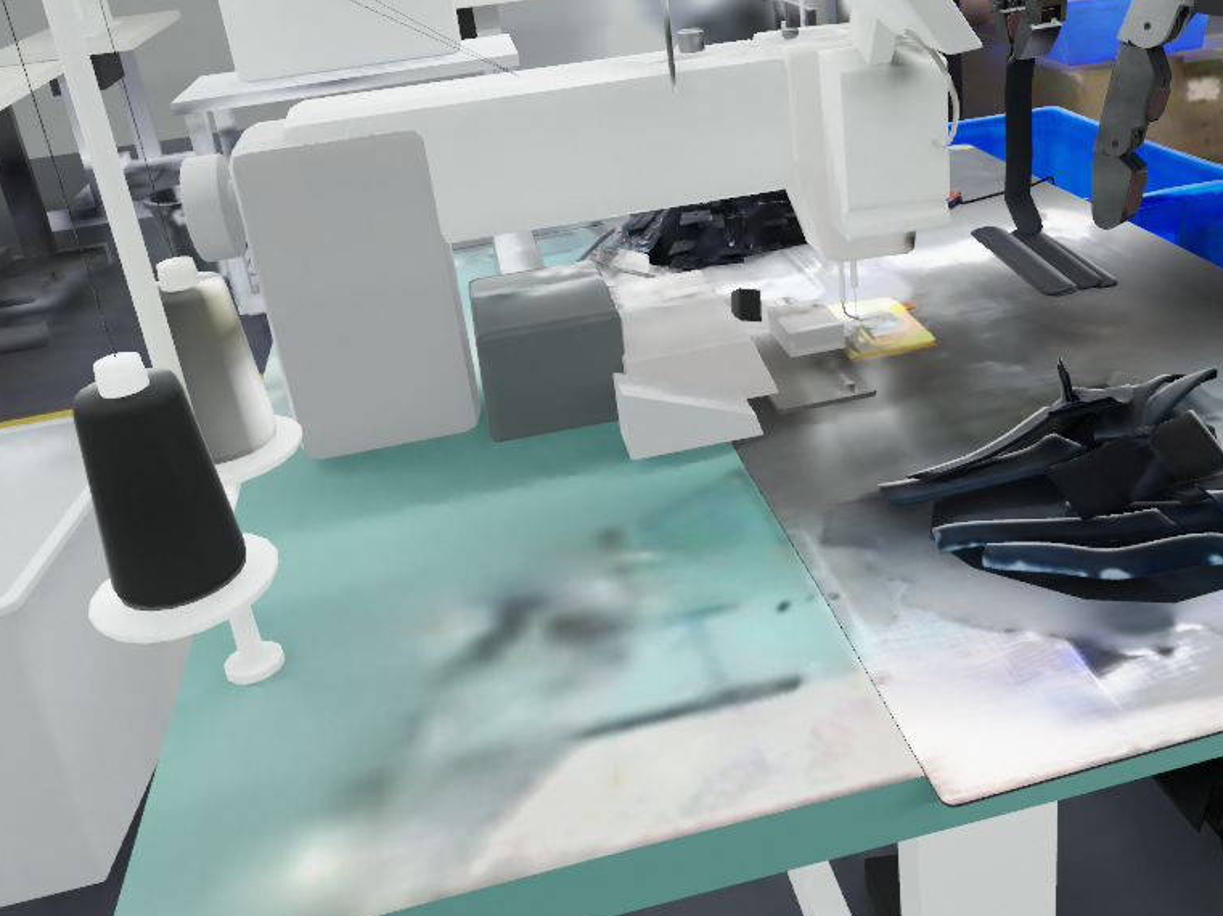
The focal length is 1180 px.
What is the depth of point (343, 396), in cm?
96.6
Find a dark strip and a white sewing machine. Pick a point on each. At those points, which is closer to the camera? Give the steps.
Dark strip: pixel (1018, 124), depth ~ 130.1 cm
White sewing machine: pixel (850, 164), depth ~ 94.5 cm
Depths: 94.5 < 130.1
Closer: white sewing machine
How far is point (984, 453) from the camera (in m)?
0.85
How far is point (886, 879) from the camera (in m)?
1.55
